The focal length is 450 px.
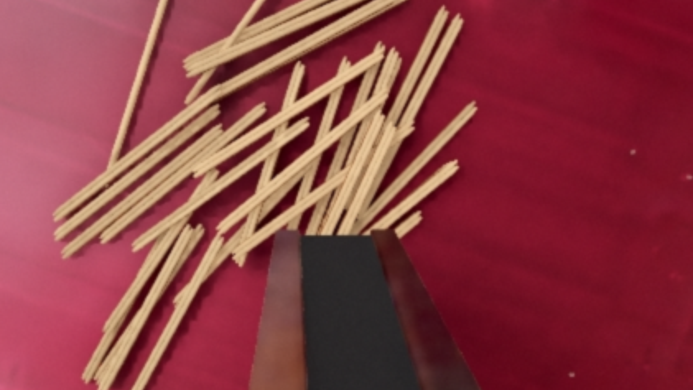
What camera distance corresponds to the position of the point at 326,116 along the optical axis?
12.2cm

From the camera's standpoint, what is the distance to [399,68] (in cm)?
12.4

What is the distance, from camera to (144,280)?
0.380ft

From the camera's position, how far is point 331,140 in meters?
0.12

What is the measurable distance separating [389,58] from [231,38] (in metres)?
0.04

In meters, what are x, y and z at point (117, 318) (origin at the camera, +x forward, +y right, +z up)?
(0.115, -0.062, -0.034)

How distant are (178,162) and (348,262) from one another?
65mm

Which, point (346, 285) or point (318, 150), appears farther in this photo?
point (318, 150)

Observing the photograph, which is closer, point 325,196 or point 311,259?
point 311,259

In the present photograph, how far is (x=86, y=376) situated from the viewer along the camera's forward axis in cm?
11.7

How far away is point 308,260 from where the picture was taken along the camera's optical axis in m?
0.08

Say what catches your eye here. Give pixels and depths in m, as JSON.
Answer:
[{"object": "light-tan wooden stick", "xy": [112, 367], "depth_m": 0.115}]

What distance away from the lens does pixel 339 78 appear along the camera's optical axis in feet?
0.39

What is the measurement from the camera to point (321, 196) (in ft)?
0.39

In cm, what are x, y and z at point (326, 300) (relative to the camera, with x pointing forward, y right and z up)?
(6.7, -0.3, -1.6)

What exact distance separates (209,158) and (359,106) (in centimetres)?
4.2

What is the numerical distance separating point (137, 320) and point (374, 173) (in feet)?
0.25
